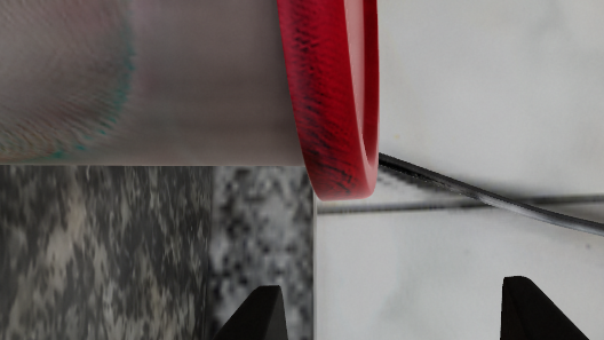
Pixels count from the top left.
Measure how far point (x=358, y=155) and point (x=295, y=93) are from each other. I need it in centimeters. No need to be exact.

~2 centimetres

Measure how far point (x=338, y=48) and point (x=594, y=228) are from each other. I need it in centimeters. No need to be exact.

~36 centimetres

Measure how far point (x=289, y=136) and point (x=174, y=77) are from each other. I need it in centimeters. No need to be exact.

~2 centimetres

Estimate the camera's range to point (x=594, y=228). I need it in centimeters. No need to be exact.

~47 centimetres

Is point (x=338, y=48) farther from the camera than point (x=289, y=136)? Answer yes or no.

no

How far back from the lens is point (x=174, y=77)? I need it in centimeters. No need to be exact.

~16 centimetres

